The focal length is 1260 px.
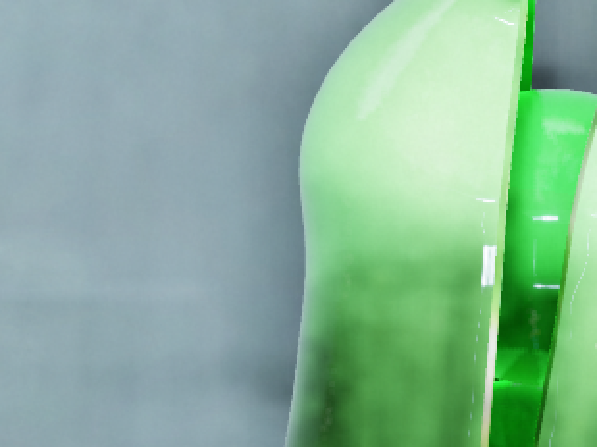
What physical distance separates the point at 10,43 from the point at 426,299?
53 mm

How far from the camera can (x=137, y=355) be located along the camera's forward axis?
0.112 metres

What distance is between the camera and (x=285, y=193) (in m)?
0.108

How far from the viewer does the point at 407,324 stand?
7.2 centimetres

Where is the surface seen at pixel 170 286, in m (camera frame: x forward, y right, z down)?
(0.110, -0.011, 0.005)

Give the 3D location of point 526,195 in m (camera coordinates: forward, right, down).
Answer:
(0.076, 0.014, -0.002)

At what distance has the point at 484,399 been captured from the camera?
0.071m

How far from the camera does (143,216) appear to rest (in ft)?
0.360

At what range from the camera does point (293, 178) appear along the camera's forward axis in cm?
10.7

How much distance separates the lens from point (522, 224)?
0.076 meters

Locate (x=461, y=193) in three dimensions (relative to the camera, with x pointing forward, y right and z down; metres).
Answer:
(0.069, 0.009, -0.002)

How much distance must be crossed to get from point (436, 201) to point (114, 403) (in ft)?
0.169

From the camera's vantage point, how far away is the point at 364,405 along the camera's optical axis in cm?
7.4

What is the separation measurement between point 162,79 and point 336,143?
3.7 centimetres

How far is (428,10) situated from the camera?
0.077m
